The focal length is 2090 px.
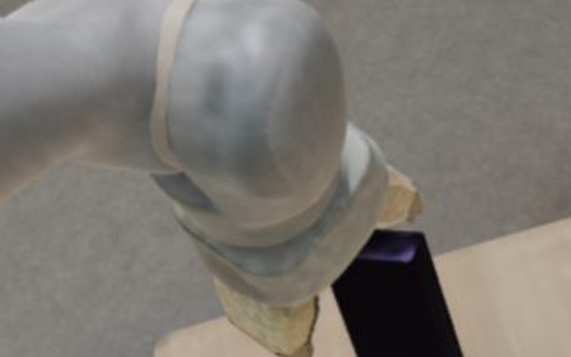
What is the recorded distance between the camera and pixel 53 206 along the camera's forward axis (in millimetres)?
2239

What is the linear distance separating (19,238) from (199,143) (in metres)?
1.429

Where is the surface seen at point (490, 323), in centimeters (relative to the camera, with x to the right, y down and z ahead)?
(12.6, 8.9, 128.5)

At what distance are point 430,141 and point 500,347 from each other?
0.888 m

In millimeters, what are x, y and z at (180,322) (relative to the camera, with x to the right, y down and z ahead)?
(-103, 141, 2045)

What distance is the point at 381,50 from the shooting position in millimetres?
2283

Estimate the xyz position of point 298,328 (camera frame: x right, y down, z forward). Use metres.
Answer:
(0.006, 0.073, 1.013)

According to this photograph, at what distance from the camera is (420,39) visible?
227.7 centimetres

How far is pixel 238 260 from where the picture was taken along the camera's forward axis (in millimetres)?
938

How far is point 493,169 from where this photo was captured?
2.085 meters

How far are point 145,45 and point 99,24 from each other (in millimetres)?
28

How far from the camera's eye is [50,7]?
790 mm

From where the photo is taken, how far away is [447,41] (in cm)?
226.1

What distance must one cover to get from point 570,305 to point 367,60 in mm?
1023

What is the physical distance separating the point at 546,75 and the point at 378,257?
105.4 centimetres

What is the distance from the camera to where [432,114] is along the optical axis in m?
2.176

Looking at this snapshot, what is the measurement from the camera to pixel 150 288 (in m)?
2.095

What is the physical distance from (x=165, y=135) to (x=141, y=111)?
1.5 centimetres
